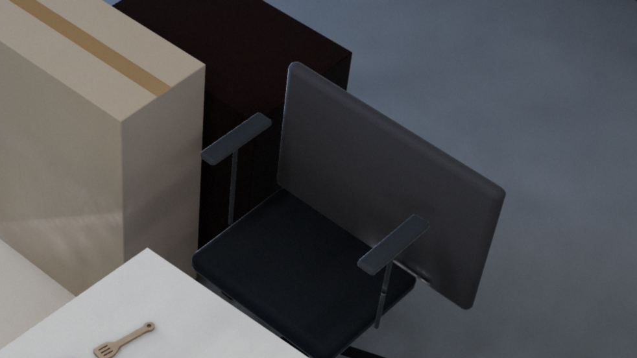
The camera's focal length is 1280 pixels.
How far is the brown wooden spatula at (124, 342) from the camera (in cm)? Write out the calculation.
Real size ~ 14.5 cm
Opposite edges: (96, 356), (155, 327)
Size in the image = sqrt((155 - 96)**2 + (356 - 327)**2) = 66 px
Distance from the camera = focal length * real size / size in the image = 1280 * 14.5 / 66 = 281.2 cm
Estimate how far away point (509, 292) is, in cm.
384.8
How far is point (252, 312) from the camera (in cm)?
321.8
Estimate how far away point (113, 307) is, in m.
2.765
